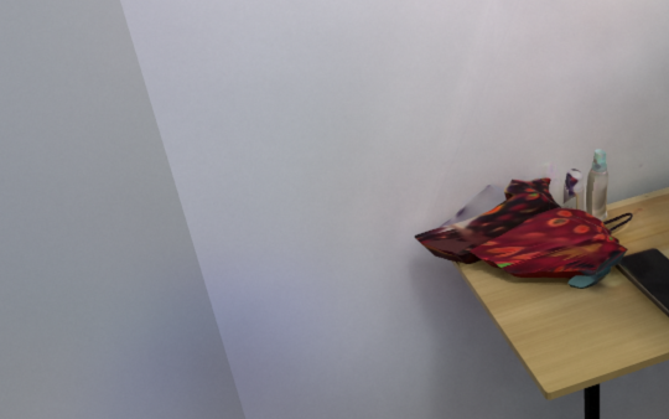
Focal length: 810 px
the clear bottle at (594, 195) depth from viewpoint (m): 1.49
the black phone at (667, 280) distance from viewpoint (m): 1.31
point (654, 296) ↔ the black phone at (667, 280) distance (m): 0.05
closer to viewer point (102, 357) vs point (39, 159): point (39, 159)
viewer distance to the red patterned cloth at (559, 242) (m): 1.37
